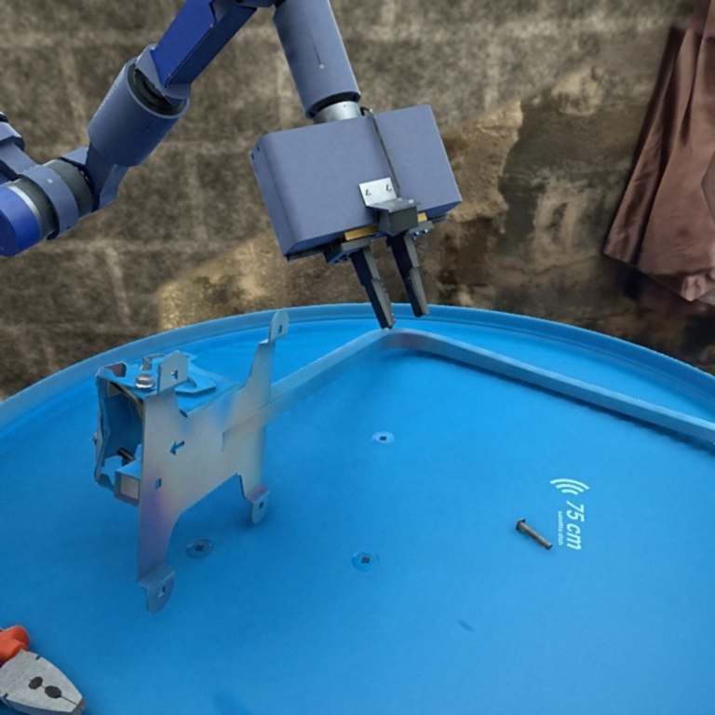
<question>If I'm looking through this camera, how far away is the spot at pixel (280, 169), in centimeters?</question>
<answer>52.0</answer>
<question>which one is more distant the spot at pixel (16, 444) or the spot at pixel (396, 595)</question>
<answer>spot at pixel (16, 444)</answer>
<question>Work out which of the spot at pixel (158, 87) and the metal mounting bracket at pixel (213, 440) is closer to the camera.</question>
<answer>metal mounting bracket at pixel (213, 440)</answer>
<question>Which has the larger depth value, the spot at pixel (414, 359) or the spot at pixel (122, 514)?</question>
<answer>spot at pixel (414, 359)</answer>
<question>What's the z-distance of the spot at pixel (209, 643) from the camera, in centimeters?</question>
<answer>44.0</answer>
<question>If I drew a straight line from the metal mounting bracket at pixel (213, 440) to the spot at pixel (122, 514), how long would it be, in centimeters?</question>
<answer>14.7</answer>
